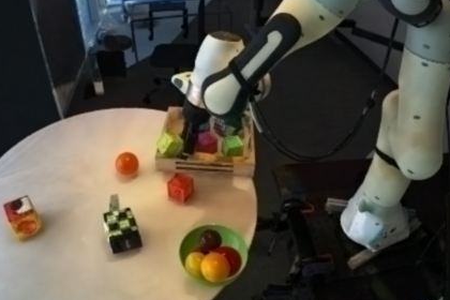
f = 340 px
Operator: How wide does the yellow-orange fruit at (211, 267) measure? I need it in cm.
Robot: 5.9 centimeters
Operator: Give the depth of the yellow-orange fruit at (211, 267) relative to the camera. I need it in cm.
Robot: 66.5 centimeters
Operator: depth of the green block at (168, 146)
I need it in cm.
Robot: 99.5 centimeters
